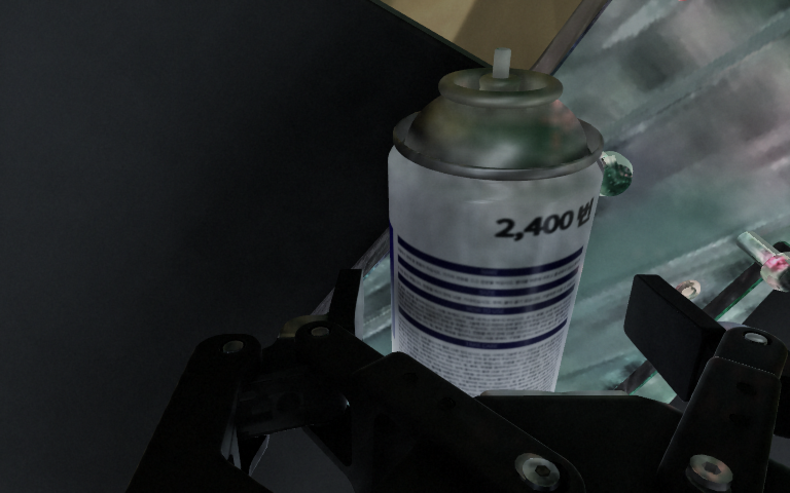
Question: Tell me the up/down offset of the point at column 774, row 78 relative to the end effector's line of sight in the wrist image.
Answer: Up 6.6 centimetres

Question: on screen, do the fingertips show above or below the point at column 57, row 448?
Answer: Above

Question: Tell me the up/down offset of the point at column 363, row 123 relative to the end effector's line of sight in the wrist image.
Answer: Up 4.9 centimetres

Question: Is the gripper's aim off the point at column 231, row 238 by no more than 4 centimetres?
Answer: Nope

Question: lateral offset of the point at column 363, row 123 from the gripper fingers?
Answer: Left 4.4 centimetres

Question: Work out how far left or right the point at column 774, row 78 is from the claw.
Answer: Right 9.2 centimetres

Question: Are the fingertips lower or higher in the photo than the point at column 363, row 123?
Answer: Lower

